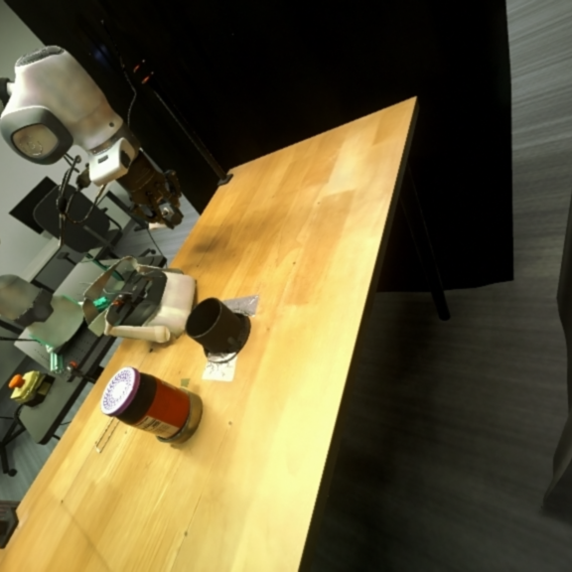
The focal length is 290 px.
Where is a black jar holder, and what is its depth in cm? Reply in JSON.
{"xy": [215, 332], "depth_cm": 46.8}
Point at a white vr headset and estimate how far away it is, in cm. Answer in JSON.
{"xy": [176, 303], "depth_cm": 61.8}
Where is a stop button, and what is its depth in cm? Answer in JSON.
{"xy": [32, 393], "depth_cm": 82.1}
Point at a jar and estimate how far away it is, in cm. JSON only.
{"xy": [167, 404], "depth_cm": 41.3}
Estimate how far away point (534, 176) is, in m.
1.295
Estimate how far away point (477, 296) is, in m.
1.143
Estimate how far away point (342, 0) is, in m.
0.592
